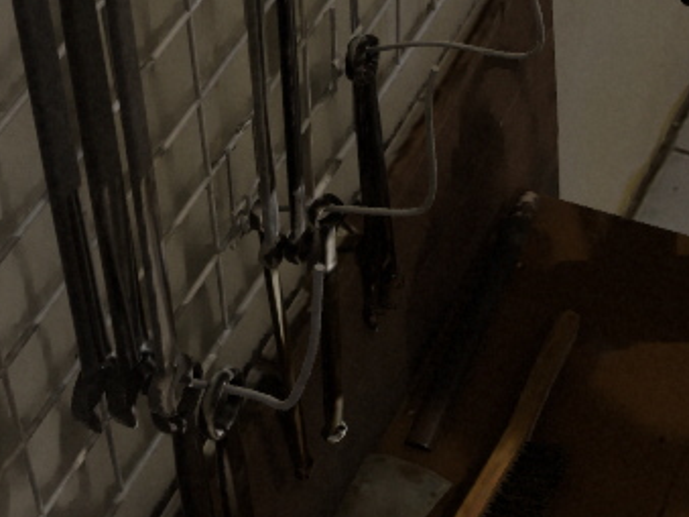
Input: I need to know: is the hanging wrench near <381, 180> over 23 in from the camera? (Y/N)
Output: Y
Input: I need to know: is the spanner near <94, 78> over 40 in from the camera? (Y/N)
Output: N
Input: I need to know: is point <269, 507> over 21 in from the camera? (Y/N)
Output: Y
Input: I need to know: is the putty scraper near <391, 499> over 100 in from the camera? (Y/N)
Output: N
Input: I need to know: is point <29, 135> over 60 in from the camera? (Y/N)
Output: N
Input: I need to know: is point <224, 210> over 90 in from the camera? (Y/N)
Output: N
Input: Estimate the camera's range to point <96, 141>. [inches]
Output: 27.2 in
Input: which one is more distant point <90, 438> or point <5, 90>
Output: Point <90, 438>
